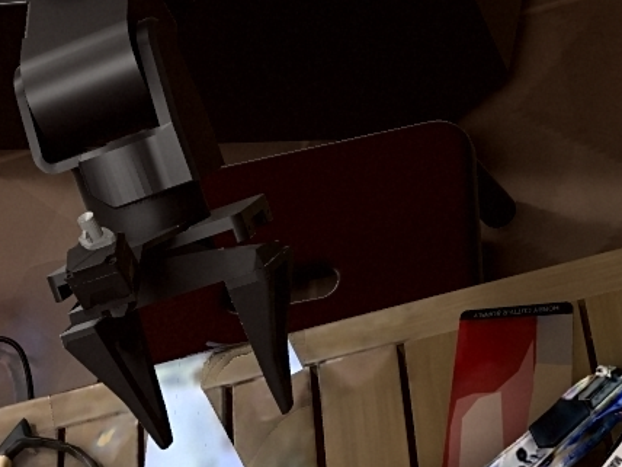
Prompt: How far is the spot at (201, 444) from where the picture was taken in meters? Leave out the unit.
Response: 0.956

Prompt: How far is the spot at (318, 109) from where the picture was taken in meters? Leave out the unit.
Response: 1.418

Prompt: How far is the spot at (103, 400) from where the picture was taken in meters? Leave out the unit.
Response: 0.997

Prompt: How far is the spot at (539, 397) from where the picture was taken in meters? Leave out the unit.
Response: 0.896

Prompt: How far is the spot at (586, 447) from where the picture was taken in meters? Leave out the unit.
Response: 0.862

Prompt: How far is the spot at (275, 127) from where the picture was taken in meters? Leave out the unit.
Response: 1.456

